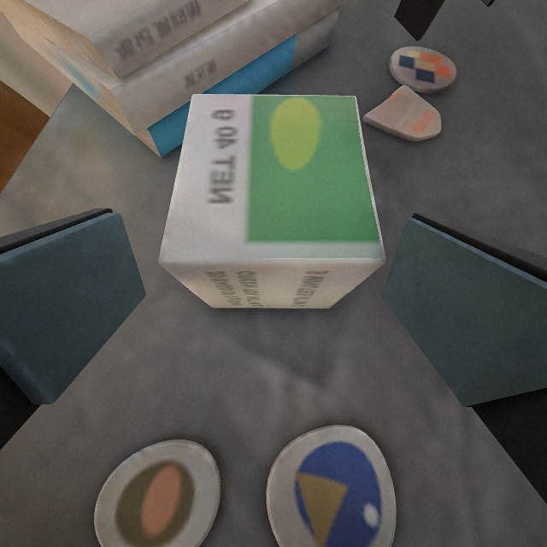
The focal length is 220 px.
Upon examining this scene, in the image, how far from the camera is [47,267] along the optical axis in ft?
0.139

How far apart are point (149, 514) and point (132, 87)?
8.96 inches

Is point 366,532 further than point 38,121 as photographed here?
No

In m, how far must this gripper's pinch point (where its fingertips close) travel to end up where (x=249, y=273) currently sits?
0.013

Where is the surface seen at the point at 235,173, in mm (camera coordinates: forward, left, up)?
(85, 15, 39)

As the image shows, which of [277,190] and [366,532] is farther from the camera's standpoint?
[366,532]

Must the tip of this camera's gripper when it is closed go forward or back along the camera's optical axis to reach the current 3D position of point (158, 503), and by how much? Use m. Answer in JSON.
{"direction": "forward", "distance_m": 0.037}

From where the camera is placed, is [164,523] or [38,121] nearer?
[164,523]

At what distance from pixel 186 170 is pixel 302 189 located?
0.045 meters

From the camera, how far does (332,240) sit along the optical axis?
0.076 metres

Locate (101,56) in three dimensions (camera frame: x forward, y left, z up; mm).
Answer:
(116, 90, 113)

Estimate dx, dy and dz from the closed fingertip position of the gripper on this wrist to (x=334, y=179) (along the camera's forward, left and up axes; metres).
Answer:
(0.014, -0.026, 0.032)

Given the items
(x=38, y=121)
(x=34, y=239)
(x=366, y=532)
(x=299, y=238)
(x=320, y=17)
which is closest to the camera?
(x=34, y=239)

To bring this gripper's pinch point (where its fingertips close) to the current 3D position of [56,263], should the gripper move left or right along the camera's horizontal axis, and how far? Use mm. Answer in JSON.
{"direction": "left", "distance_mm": 40}

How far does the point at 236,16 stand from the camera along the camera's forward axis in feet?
0.511

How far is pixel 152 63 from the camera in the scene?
135 millimetres

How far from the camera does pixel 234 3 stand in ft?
0.499

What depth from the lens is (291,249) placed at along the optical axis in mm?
75

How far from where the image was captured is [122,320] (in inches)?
2.52

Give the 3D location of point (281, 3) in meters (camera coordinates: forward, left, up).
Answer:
(0.166, -0.006, 0.202)

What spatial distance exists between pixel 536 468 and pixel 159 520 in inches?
5.83

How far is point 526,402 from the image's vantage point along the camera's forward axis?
0.036 m

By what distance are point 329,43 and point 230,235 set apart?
0.947 feet

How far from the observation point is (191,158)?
8.8 centimetres

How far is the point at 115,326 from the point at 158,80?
0.157 metres

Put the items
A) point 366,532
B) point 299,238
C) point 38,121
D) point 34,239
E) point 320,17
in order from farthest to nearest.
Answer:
point 38,121, point 320,17, point 366,532, point 299,238, point 34,239

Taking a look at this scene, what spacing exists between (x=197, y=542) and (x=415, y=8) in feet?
1.199
